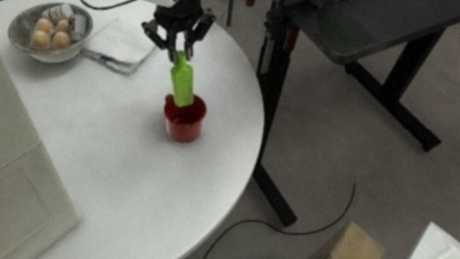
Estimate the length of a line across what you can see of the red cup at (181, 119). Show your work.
Physical size ≈ 7.7 cm
Opposite edges: (166, 119), (204, 119)
Size in the image = 204 − 166 = 38 px
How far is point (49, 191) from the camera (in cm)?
60.4
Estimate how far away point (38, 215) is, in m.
0.623
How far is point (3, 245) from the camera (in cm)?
60.0
